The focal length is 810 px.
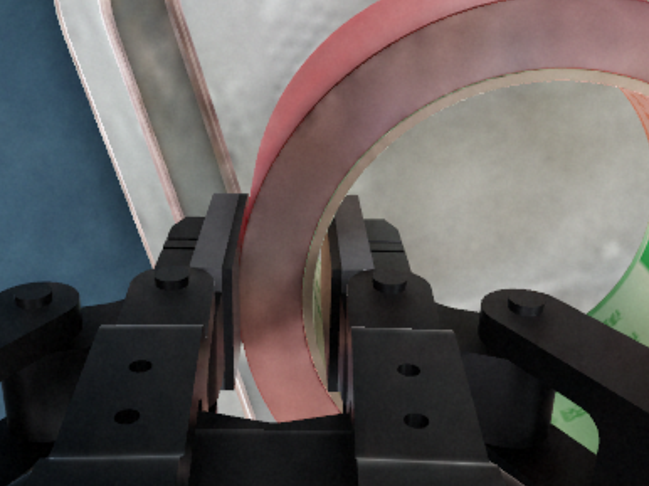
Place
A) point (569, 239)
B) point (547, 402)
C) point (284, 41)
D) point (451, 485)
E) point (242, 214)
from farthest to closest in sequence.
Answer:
point (569, 239)
point (284, 41)
point (242, 214)
point (547, 402)
point (451, 485)

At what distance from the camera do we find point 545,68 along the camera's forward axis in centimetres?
12.4

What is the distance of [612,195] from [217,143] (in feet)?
0.326

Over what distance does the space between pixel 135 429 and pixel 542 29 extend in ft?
0.277

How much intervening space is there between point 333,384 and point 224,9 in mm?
95

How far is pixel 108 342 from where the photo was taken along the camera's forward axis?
0.090 meters

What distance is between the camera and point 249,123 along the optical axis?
0.194m

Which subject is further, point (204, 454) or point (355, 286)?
point (355, 286)

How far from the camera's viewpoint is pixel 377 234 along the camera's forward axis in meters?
0.147

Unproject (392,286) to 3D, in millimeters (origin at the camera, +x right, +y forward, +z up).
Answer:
(10, 114, -6)

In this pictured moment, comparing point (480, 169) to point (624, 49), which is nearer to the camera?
point (624, 49)

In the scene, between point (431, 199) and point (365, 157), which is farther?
point (431, 199)

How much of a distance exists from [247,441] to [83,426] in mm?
17

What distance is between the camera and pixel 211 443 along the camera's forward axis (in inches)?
3.30

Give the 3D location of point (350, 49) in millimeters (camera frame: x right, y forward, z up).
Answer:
(4, 137, 33)

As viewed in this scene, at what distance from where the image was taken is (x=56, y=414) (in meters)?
0.110

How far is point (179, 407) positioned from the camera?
79 millimetres

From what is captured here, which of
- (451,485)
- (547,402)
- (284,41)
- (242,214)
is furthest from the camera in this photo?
(284,41)

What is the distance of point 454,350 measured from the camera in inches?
3.57

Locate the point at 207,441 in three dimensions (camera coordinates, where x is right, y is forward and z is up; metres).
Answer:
(-0.012, 0.084, -0.021)

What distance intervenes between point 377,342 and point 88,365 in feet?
0.105

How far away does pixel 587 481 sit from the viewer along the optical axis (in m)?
0.109

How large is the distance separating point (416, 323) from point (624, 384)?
26 millimetres
